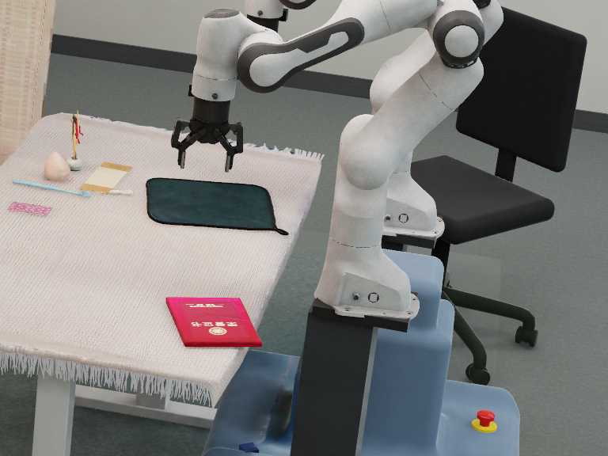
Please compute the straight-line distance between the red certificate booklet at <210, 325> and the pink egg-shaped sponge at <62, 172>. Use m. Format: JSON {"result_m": 0.9}
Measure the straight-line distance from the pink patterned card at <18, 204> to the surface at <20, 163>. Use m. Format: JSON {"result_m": 0.3}
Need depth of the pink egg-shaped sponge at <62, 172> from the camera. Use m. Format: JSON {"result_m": 4.7}
